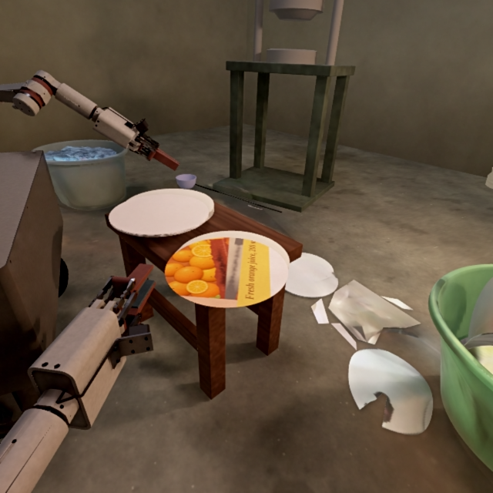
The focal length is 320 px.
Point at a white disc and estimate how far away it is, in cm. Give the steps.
Position in the image: (152, 219)
Edges: (109, 219), (208, 209)
Apparent span = √((208 - 109)² + (219 - 209)²) = 100 px
Physical span ≈ 20.2 cm
Distance = focal length × physical span / apparent span = 320 × 20.2 / 100 = 64.6 cm
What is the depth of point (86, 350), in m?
0.296
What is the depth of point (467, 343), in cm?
48.9
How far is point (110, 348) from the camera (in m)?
0.330
